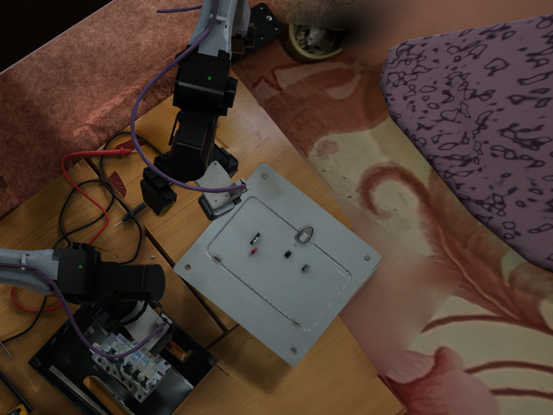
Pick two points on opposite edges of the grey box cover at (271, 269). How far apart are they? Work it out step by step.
Real size ≈ 24.3 cm
Edges: (233, 318), (321, 207)
Size in the image = sqrt((321 - 233)^2 + (318 - 207)^2) = 142 px
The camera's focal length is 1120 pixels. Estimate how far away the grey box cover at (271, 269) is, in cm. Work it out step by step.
Distance = focal length * real size / size in the image = 1120 * 24.3 / 142 = 191.7 cm
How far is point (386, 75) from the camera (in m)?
1.991
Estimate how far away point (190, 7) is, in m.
1.929
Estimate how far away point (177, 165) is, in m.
1.588
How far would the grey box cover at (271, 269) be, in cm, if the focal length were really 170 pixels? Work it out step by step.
Distance = focal length * real size / size in the image = 170 * 24.3 / 142 = 29.1 cm
